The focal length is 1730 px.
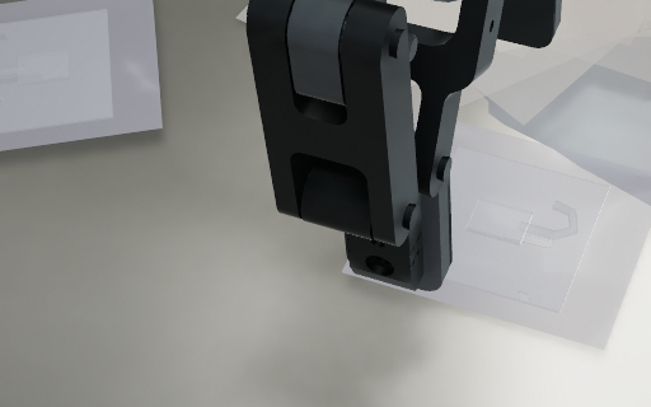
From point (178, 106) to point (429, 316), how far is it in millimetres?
95

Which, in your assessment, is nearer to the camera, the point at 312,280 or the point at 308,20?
the point at 308,20

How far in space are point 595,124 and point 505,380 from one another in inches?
3.08

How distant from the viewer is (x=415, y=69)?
32.6 centimetres

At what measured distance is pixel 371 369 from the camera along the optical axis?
40.5 cm

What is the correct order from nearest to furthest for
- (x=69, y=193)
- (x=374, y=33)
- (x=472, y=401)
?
(x=374, y=33), (x=472, y=401), (x=69, y=193)

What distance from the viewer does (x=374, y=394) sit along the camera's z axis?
401 millimetres

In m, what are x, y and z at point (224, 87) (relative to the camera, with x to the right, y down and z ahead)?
(-0.027, -0.031, 0.463)

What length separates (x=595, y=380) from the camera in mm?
399

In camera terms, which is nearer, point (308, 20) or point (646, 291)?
point (308, 20)

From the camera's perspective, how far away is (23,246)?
436 mm

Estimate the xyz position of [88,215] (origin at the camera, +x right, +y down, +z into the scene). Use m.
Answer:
(-0.060, 0.003, 0.440)

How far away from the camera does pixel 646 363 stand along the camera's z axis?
0.400 metres

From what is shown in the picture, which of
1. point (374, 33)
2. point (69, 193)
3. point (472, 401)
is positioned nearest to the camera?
point (374, 33)

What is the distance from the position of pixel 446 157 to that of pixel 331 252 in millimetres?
96

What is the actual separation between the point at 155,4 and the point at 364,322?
4.87 inches

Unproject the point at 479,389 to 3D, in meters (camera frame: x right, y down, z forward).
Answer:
(0.036, 0.043, 0.400)

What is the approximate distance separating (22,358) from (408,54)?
0.161 meters

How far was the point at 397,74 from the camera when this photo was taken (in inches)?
11.47

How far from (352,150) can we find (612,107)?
156mm

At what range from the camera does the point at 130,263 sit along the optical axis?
0.430 meters

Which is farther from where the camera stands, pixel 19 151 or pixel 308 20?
pixel 19 151

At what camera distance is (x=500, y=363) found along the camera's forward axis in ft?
1.324
